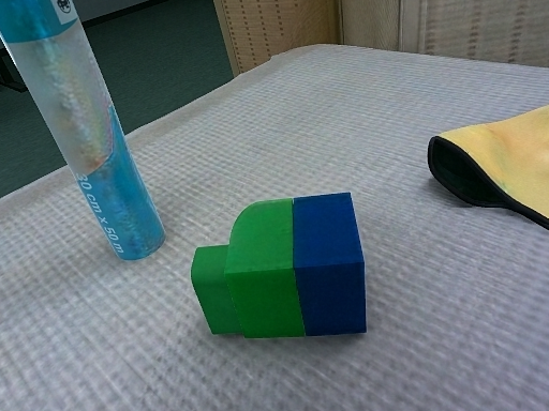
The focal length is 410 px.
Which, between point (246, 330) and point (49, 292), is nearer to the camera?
point (246, 330)

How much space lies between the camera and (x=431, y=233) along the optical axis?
1.023ft

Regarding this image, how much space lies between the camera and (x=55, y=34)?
0.235 metres

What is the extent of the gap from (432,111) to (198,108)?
0.312m

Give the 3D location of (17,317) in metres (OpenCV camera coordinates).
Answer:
(-0.194, 0.085, 0.309)

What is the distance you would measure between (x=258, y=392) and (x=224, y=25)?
53.51 inches

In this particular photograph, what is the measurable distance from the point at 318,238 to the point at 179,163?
10.63 inches

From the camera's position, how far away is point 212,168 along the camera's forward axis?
44.0cm

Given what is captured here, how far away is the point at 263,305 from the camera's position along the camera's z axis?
24.2cm

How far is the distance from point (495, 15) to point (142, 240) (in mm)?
628

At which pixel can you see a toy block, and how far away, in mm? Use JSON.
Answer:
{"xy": [334, 247], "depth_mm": 229}

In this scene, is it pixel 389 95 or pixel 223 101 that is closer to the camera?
pixel 389 95

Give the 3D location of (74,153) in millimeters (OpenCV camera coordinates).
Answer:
(-136, -35, 276)

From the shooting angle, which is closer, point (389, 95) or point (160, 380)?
point (160, 380)

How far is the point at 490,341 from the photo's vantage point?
0.778ft

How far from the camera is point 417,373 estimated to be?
0.229m

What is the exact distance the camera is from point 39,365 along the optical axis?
0.270 m

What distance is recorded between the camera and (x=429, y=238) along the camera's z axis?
30.9 cm
